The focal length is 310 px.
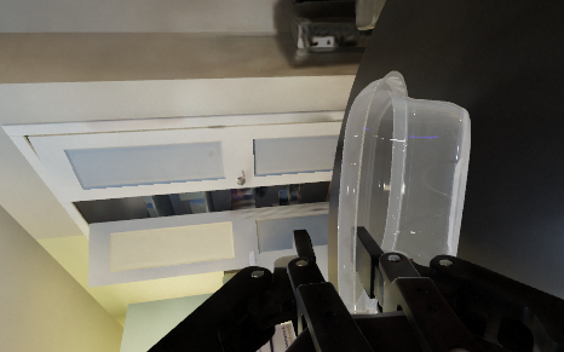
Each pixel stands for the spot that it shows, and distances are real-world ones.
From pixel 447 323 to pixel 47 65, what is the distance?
6.714ft

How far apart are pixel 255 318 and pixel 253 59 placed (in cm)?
181.4

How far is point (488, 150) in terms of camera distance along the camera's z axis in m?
0.23

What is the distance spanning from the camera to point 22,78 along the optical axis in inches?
59.85

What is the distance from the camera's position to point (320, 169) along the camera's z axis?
2.15m

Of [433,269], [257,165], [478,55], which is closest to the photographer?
[433,269]

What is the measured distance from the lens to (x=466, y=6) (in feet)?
0.80

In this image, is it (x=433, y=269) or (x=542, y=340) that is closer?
(x=542, y=340)

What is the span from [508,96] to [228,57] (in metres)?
1.75

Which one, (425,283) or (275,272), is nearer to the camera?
(425,283)

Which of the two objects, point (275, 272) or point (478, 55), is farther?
point (478, 55)

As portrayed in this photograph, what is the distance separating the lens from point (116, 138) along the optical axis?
5.815ft

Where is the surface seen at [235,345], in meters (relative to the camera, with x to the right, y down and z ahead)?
(-0.015, 0.056, 0.099)

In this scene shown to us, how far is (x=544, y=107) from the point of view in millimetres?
186

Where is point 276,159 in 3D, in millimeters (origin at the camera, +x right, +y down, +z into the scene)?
(-35, -103, 2029)

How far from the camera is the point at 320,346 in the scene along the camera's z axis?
7.4 centimetres

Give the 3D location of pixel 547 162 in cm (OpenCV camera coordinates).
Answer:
(16.2, -0.7, 18.5)

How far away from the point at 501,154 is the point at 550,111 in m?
0.04

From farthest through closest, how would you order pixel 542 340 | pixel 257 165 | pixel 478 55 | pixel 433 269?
1. pixel 257 165
2. pixel 478 55
3. pixel 433 269
4. pixel 542 340

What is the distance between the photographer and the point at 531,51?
0.19 m

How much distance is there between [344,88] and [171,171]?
1161 millimetres

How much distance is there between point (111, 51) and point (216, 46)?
0.56 metres

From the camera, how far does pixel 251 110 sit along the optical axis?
5.839ft
